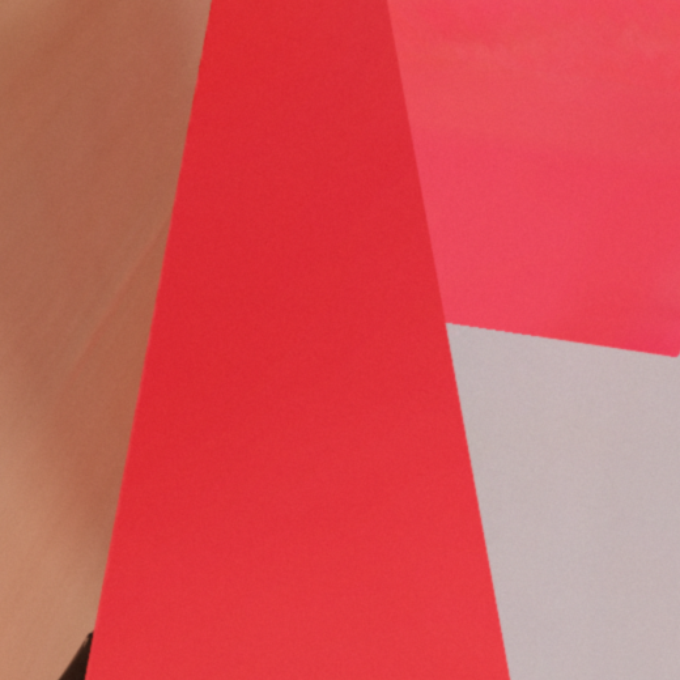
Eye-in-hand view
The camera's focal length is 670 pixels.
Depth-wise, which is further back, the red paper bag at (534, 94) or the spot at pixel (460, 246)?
the spot at pixel (460, 246)
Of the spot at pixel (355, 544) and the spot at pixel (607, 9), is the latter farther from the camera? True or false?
true
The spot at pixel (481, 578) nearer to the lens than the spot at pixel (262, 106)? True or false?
true
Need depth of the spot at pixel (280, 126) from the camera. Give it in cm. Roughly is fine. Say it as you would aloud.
twelve centimetres
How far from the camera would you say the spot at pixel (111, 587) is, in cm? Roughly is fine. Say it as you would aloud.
seven centimetres
